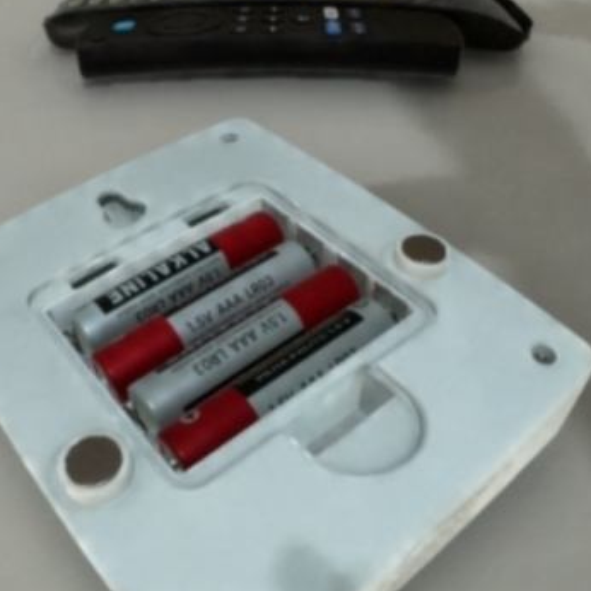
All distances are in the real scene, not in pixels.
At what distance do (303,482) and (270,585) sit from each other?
15 millimetres

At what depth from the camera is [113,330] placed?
105 mm

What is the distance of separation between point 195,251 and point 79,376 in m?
0.03

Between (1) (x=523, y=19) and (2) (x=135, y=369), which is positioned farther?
(1) (x=523, y=19)

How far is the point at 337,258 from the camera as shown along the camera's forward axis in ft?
0.38

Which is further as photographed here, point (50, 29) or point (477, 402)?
point (50, 29)

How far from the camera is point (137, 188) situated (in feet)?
0.42

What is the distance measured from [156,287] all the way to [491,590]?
78 mm

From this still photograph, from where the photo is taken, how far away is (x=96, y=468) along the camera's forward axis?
0.08 m

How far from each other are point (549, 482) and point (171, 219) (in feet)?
0.29

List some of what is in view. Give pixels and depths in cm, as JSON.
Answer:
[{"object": "small black remote", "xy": [125, 48], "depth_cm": 21.1}, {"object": "large black remote", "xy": [462, 0], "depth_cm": 24.8}]

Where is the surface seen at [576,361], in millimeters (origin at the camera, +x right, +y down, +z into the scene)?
(45, 10, 95)

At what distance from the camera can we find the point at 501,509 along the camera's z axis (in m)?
0.11

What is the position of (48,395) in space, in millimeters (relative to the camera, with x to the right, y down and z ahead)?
(-37, 14, 90)

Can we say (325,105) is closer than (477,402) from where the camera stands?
No

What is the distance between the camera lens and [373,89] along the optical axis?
0.728ft

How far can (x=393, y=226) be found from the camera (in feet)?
0.39

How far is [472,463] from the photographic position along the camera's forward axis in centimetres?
8.2
